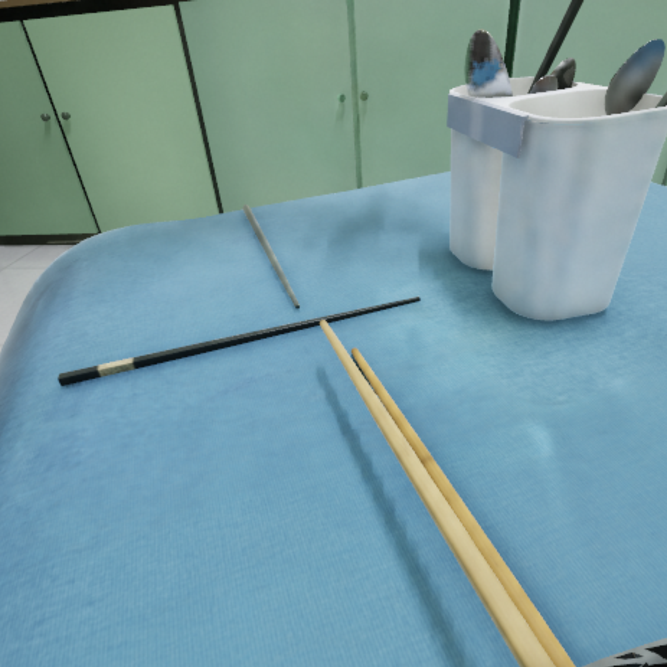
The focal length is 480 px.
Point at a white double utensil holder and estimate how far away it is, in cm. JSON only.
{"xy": [582, 199], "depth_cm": 26.2}
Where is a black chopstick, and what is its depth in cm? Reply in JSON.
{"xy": [543, 68], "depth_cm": 35.1}
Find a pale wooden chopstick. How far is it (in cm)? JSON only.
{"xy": [432, 502], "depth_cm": 16.1}
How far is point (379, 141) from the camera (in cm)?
154.9
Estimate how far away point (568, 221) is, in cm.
27.0
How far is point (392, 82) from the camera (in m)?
1.45
